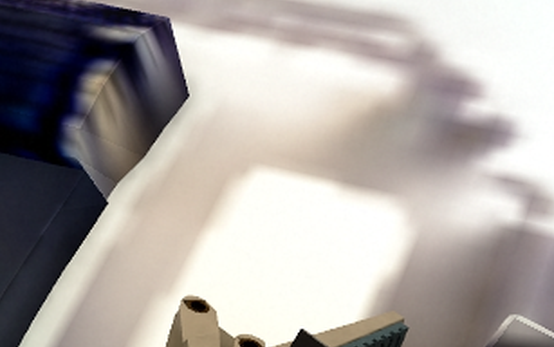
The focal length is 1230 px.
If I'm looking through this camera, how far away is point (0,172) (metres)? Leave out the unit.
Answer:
0.472
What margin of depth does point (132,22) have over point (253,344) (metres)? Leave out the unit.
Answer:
0.182
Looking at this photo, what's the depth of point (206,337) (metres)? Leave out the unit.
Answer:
0.295
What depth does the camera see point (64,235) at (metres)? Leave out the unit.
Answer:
0.458
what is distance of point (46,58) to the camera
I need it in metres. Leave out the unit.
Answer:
0.470
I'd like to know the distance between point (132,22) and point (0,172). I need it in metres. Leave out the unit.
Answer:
0.077
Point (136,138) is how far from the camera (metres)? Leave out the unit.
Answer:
0.482
